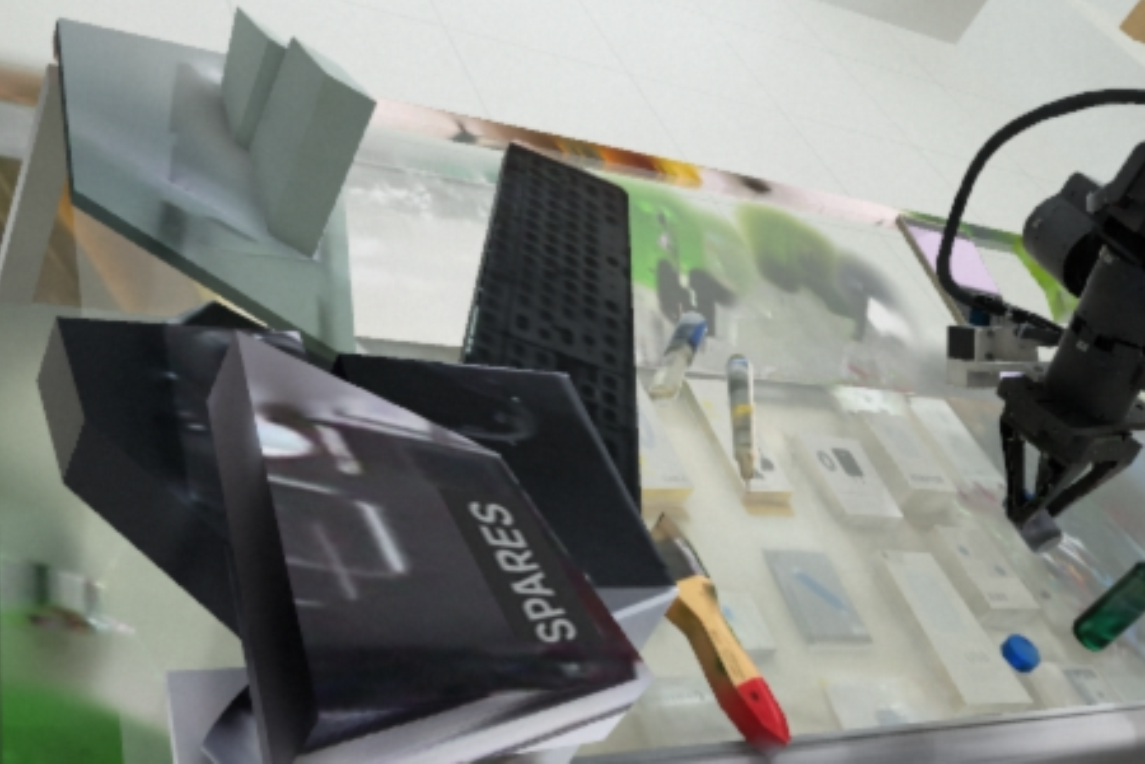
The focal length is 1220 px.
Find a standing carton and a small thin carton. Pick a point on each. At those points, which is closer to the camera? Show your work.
Standing carton: at (324, 105), depth ≈ 78.2 cm
Small thin carton: at (258, 52), depth ≈ 87.6 cm
Comparison: 78.2 < 87.6
Closer to the camera: standing carton
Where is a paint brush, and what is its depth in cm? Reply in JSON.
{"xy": [762, 724], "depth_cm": 68.1}
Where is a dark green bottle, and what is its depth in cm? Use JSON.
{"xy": [1128, 599], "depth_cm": 88.0}
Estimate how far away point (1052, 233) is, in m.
0.837
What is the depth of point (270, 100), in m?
0.868
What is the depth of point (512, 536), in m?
0.444
